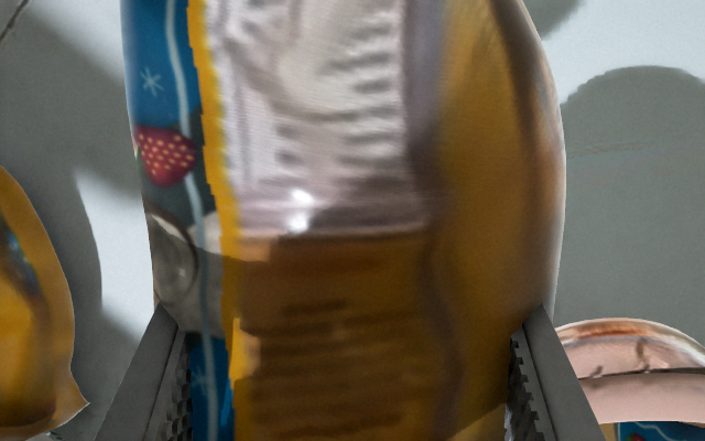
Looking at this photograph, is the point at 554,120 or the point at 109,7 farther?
the point at 109,7

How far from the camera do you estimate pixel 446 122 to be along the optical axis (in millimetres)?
96

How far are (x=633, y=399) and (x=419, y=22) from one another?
0.21 metres

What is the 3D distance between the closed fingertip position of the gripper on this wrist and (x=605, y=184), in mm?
298

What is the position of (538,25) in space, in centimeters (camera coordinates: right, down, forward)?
(12.3, -12.9, 36.8)

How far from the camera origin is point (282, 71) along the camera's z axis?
0.09 meters

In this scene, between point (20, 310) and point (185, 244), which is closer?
point (185, 244)

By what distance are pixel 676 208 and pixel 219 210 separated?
378mm

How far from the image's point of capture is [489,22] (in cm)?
9.9

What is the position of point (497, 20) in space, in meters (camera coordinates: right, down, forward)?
(0.026, -0.036, 0.101)

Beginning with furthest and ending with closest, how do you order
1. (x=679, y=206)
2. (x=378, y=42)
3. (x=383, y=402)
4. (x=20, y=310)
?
(x=679, y=206), (x=20, y=310), (x=383, y=402), (x=378, y=42)

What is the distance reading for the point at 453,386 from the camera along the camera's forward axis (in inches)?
4.54

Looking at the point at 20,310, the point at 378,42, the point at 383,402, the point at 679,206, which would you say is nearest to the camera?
the point at 378,42

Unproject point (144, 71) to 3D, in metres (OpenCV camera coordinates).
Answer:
(-0.039, -0.028, 0.103)

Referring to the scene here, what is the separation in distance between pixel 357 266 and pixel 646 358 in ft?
0.63

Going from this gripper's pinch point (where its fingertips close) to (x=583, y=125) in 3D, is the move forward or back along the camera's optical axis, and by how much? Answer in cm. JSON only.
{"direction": "forward", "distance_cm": 23.0}

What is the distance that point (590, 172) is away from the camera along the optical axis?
38.4 centimetres

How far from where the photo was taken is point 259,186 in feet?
0.32

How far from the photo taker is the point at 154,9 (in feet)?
0.32

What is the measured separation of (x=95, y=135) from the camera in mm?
395

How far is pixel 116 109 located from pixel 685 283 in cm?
42.2

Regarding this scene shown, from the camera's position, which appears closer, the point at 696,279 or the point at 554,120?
the point at 554,120

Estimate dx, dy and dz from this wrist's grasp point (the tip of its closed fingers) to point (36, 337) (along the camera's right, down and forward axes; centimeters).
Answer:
(-20.7, 6.3, 21.6)

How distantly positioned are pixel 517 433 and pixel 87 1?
39.1 centimetres

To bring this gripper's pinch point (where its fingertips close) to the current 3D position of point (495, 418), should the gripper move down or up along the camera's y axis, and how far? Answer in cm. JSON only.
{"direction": "down", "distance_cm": 2.9}

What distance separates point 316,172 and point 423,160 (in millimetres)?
19

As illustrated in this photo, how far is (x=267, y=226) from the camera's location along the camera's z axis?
0.10 meters
